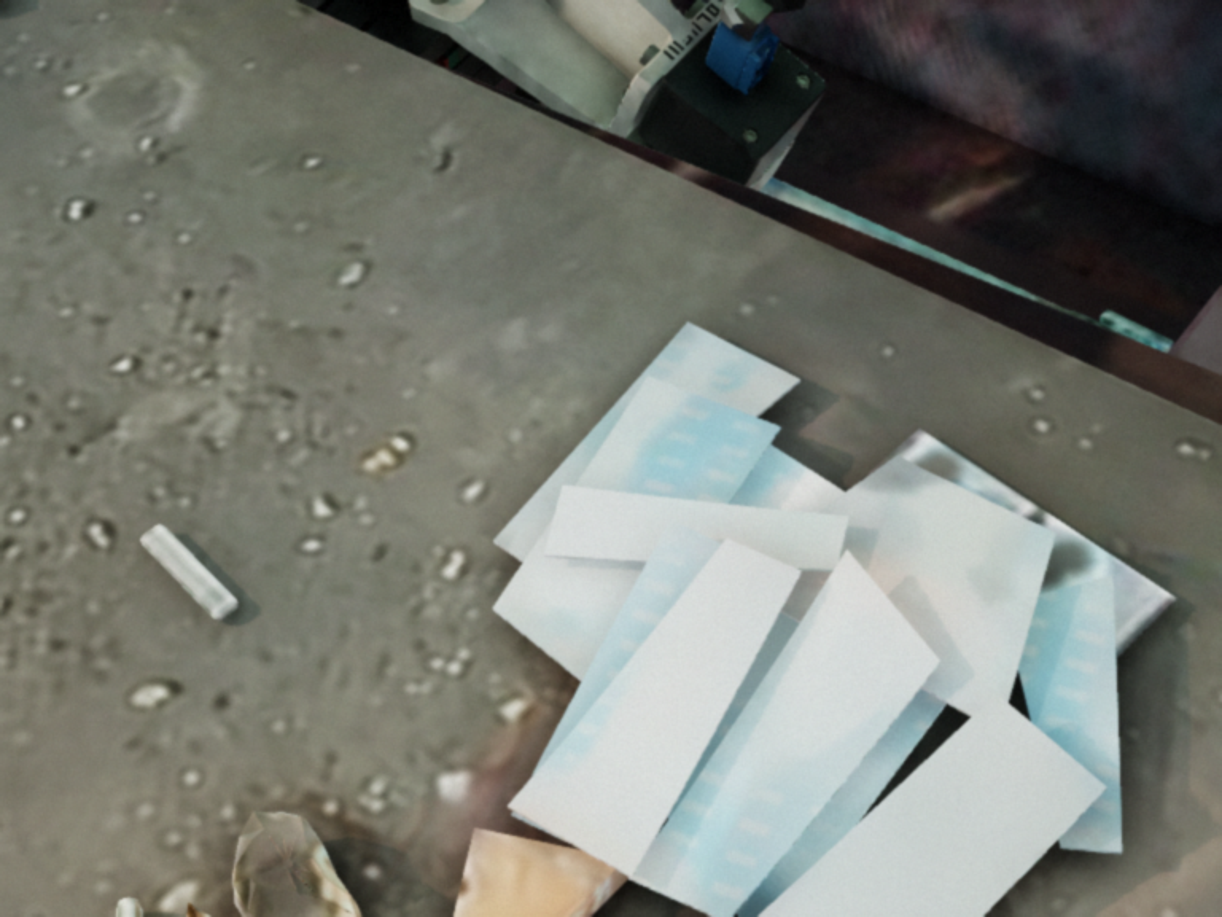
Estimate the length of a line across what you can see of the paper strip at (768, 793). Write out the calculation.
Physical span ≈ 5.0 cm
Opposite edges: (693, 907), (894, 605)
Span in the image = √((894 − 693)² + (907 − 605)²) = 363 px
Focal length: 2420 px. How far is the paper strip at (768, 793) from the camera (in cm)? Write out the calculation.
Depth = focal length × physical span / span in the image = 2420 × 5.0 / 363 = 33.3 cm
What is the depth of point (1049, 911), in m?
0.31
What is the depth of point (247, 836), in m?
0.32
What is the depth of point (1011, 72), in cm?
68.2
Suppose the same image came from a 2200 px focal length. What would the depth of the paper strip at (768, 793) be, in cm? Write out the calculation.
Depth = focal length × physical span / span in the image = 2200 × 5.0 / 363 = 30.3 cm
